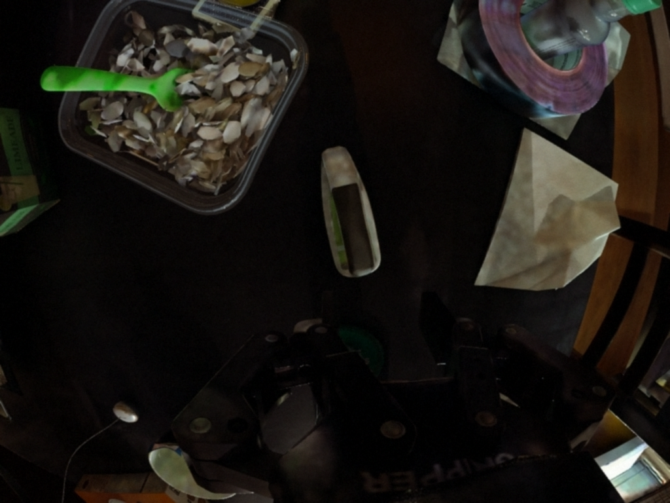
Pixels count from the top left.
Tool tip moves 4.3 cm along its heading. Still short of the green plastic utensil afterwards?
Answer:
yep
what's the side-to-side gap from the fingers to the white scrub brush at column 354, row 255
Answer:
0.8 cm to the left
How far do I need to slide sideways to line up with the white napkin at column 555, row 207?
Answer:
20.5 cm to the right
Along the direction of approach, how far does the white scrub brush lie ahead of the tips?
Answer:
5.5 cm
need to line the fingers up with the green plastic utensil, which way, left or right?
Answer:
left
how much do we shift the wrist sideways to center the fingers on the surface at column 106, row 109
Answer:
21.0 cm to the left
